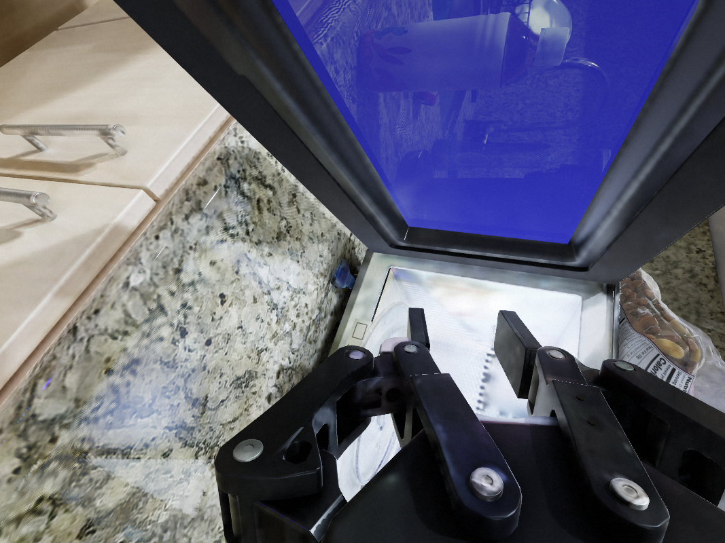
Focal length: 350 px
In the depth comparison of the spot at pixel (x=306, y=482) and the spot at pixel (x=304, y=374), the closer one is the spot at pixel (x=306, y=482).
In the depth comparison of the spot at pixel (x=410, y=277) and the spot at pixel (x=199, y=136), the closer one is the spot at pixel (x=199, y=136).
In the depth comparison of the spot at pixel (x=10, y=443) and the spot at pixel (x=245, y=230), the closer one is the spot at pixel (x=10, y=443).
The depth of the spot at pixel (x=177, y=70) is 44.8 centimeters.
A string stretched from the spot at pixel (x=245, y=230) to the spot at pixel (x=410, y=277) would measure 22.6 centimeters.
